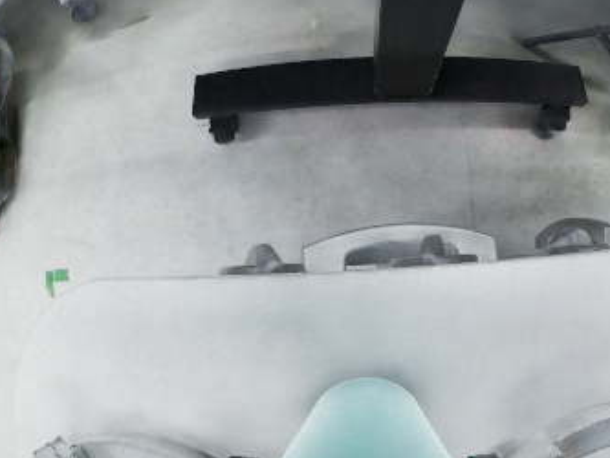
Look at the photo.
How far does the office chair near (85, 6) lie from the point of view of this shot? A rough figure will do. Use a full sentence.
The picture puts the office chair near (85, 6) at a depth of 64 centimetres.

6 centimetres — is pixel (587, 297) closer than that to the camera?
No

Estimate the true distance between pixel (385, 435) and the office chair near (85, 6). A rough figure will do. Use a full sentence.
The office chair near (85, 6) lies at a distance from pixel (385, 435) of about 93 centimetres.

